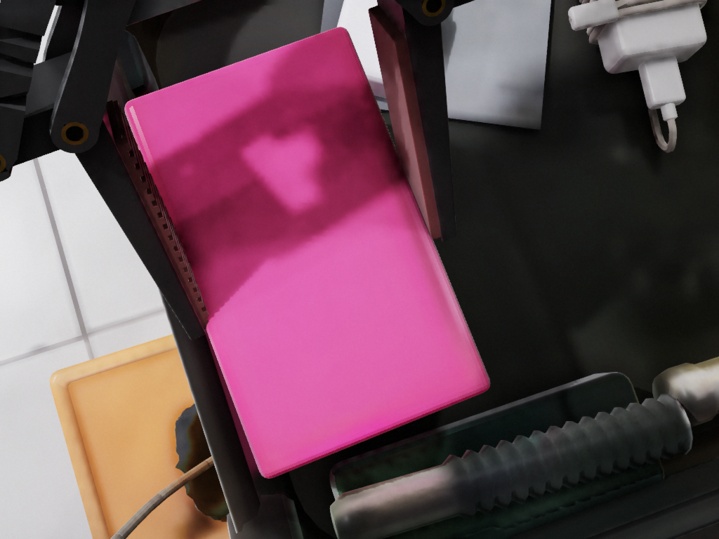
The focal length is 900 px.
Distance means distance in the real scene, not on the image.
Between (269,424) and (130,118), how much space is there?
0.10m

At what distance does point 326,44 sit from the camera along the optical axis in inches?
10.83

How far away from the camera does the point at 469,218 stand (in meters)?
0.35

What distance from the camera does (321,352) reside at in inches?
10.33

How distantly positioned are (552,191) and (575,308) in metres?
0.05

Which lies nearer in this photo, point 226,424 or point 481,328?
point 226,424

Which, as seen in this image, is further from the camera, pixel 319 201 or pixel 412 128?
pixel 319 201

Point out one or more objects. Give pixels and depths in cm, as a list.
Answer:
- white charger (647, 38): 34.0 cm
- dark grey ribbed cylinder (491, 457): 29.3 cm
- power cord (173, 488): 51.4 cm
- pink box (267, 154): 26.9 cm

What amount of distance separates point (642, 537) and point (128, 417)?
439 millimetres

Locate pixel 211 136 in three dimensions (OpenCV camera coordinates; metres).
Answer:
(-0.044, -0.040, 0.269)

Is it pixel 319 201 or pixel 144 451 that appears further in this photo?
pixel 144 451

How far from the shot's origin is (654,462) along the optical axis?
12.04 inches

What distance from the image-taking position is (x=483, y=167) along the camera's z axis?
358 mm

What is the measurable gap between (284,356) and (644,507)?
0.439 feet

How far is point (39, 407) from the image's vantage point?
0.93 meters

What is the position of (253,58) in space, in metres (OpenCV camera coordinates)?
(-0.032, -0.064, 0.274)

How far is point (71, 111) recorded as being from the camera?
0.20 m

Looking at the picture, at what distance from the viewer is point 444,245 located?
0.35 meters
